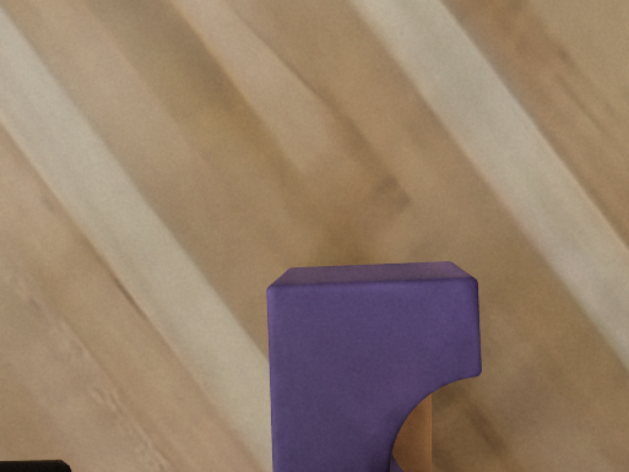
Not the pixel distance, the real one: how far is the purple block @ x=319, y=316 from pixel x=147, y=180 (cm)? The direct distance between the purple block @ x=319, y=316 and pixel x=147, y=180 works out to 15.0 cm.
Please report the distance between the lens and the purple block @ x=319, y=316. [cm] The range from the camera to the purple block @ x=319, y=316 is 12.7 cm.
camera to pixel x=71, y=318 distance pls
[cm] The depth at pixel x=71, y=318 is 26.2 cm.
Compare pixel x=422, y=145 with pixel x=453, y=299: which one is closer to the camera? Comparing pixel x=422, y=145 with pixel x=453, y=299, the nearer to the camera is pixel x=453, y=299.
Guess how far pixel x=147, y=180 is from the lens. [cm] Pixel x=147, y=180 is at a depth of 25.9 cm.
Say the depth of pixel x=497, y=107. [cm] The z-distance from the camera to pixel x=497, y=107 is 24.9 cm.
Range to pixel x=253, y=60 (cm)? The range from the camera to pixel x=253, y=60 is 25.5 cm.
